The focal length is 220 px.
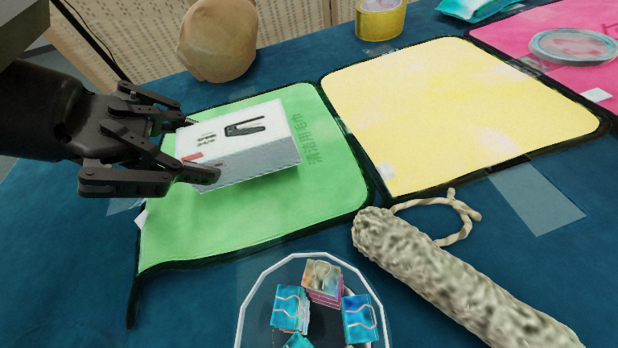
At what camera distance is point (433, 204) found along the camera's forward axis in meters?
0.243

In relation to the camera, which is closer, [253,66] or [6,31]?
[6,31]

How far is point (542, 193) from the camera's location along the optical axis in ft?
0.757

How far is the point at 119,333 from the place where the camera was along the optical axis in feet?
0.714

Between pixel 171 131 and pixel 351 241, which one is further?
pixel 171 131

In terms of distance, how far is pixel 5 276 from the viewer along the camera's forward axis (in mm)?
276

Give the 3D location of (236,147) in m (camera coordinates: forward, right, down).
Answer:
(0.231, -0.075, -0.028)

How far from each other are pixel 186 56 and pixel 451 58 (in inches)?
18.82

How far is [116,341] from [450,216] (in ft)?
1.163

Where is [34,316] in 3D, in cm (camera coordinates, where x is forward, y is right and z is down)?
(24.0, -29.8, 15.5)

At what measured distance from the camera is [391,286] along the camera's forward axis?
0.204 meters

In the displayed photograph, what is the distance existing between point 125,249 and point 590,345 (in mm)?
446

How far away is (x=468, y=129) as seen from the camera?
291mm

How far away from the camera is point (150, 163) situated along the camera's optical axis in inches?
8.14

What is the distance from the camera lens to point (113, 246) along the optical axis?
276mm

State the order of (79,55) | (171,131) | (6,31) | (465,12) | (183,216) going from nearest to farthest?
(6,31), (171,131), (183,216), (465,12), (79,55)

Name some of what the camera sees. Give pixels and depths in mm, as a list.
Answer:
- rope [478,295]: 154 mm
- white box [247,130]: 242 mm
- brown rounded toy [220,33]: 364 mm
- yellow towel [429,123]: 307 mm

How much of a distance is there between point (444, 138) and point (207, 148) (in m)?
0.290
